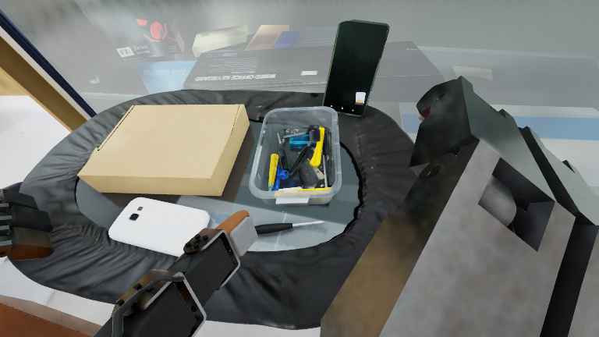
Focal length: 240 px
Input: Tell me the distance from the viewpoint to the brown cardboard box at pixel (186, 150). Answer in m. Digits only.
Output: 0.350
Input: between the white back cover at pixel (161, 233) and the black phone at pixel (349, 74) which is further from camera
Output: black phone
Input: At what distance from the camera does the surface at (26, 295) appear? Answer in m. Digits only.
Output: 0.623
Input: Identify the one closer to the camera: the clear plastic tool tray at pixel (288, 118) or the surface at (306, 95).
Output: clear plastic tool tray at pixel (288, 118)
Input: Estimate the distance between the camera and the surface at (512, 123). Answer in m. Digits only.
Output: 0.103
